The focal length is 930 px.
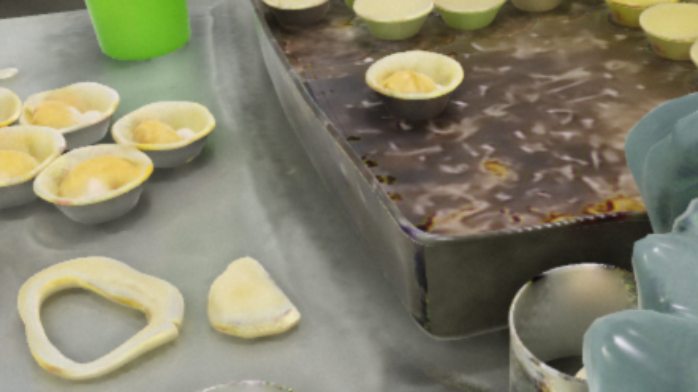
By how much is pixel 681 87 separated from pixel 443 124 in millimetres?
140

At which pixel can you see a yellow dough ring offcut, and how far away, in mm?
[141, 296], 401 mm

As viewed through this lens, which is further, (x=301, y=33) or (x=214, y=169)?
(x=301, y=33)

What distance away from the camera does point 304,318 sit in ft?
1.290

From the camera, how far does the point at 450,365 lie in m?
0.363

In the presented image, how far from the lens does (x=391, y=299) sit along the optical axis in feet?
1.306

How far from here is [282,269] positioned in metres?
0.421

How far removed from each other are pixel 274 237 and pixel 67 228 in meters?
0.103

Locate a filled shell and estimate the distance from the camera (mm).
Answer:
(7, 158), 482 mm

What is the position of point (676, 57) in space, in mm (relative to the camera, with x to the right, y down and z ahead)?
(196, -83, 546)

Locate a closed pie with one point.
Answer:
[464,10]

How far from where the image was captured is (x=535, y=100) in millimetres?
524

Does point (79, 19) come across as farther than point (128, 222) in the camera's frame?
Yes

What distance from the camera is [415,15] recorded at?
0.584 m

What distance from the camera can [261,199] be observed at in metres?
0.468

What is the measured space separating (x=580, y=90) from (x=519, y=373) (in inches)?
10.17

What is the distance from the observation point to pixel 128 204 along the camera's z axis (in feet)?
1.519

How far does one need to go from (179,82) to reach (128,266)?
18.8 cm

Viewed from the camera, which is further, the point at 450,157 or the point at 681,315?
the point at 450,157

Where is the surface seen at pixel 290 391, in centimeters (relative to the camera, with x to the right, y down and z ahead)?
(-2.0, 6.6, 32.1)
